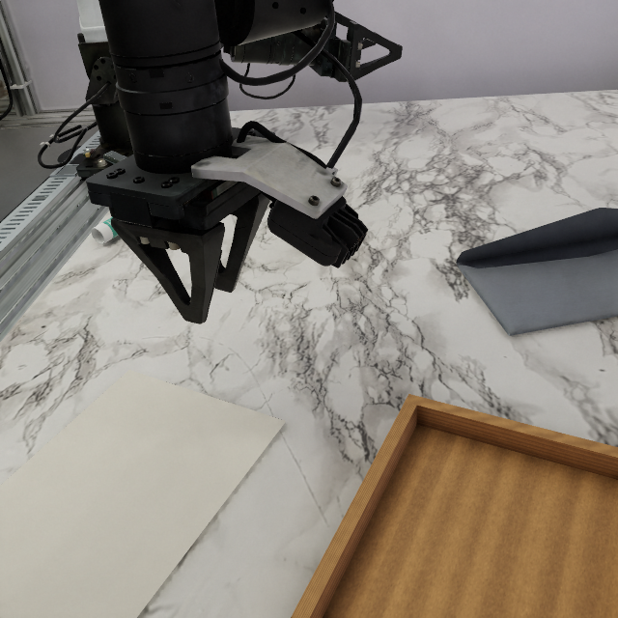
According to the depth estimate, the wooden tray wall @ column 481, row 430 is 39cm from the camera.
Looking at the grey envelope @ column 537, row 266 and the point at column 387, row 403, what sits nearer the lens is the point at column 387, row 403.
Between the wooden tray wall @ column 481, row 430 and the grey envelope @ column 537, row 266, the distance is 22cm.
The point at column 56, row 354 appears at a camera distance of 52cm.
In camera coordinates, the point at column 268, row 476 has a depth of 40cm.
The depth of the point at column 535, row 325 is 49cm.
